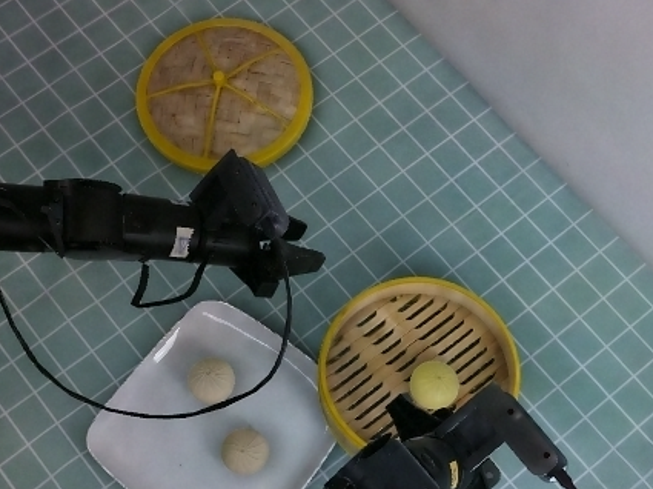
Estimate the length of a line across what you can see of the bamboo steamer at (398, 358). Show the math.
Real span ≈ 22.2 cm
Opposite edges: (318, 386), (503, 322)
Span in pixels = √((503 − 318)² + (386 − 322)²) = 196 px
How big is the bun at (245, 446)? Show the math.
Real span ≈ 5.2 cm
Opposite edges: (245, 427), (245, 475)
Span in pixels = 475 − 427 = 48 px
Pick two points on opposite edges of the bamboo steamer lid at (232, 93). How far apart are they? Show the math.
Real span ≈ 21.9 cm
Opposite edges: (137, 106), (311, 83)
Span in pixels = √((311 − 137)² + (106 − 83)²) = 176 px
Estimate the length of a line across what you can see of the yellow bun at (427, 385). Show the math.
Real span ≈ 5.3 cm
Opposite edges: (410, 385), (459, 385)
Span in pixels = 459 − 410 = 49 px
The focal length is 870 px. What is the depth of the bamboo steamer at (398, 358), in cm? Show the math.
Depth = focal length × real span / span in pixels = 870 × 22.2 / 196 = 98.5 cm
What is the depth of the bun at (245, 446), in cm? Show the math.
Depth = focal length × real span / span in pixels = 870 × 5.2 / 48 = 94.2 cm
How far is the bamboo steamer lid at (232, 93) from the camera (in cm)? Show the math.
Depth = focal length × real span / span in pixels = 870 × 21.9 / 176 = 108.3 cm
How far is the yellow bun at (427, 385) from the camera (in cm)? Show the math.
Depth = focal length × real span / span in pixels = 870 × 5.3 / 49 = 94.1 cm
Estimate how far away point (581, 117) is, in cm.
97.6
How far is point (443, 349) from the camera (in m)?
0.994
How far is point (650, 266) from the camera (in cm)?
107.0
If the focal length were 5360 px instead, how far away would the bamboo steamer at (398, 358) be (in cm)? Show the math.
Depth = focal length × real span / span in pixels = 5360 × 22.2 / 196 = 607.1 cm
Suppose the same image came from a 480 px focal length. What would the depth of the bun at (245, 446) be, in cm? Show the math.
Depth = focal length × real span / span in pixels = 480 × 5.2 / 48 = 52.0 cm
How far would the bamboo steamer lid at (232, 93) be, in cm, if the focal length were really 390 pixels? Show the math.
Depth = focal length × real span / span in pixels = 390 × 21.9 / 176 = 48.5 cm
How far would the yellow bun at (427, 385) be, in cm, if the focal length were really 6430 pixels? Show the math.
Depth = focal length × real span / span in pixels = 6430 × 5.3 / 49 = 695.5 cm
